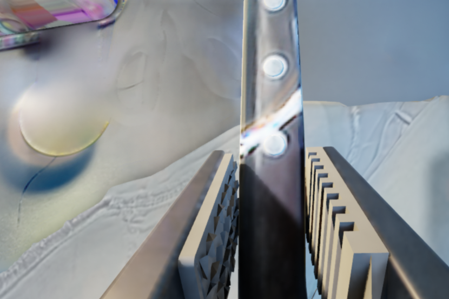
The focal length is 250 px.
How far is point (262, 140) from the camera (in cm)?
6.7
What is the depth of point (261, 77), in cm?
7.1
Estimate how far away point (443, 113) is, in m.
0.176
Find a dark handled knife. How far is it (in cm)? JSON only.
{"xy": [263, 297], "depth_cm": 5.8}
